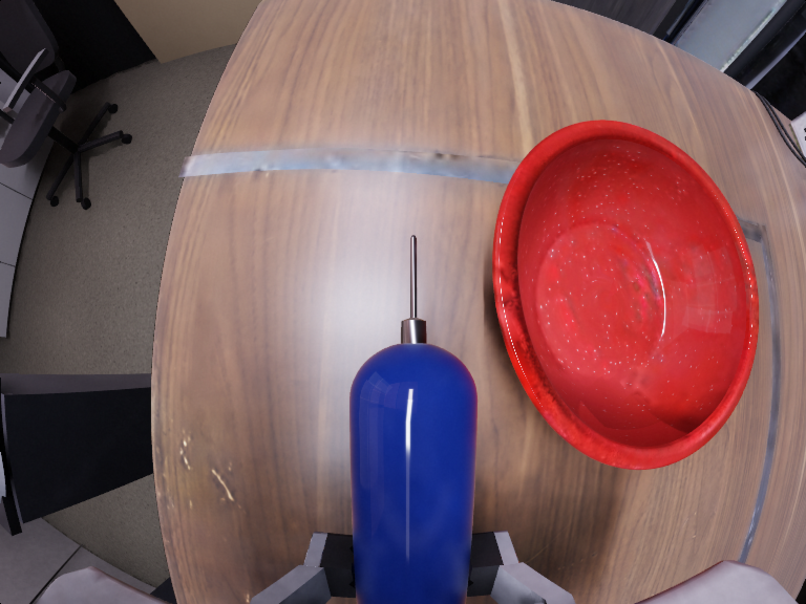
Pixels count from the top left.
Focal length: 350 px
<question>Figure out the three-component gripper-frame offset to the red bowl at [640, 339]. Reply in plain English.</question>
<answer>Go 5.3 in right, 2.0 in up and 3.0 in forward.</answer>
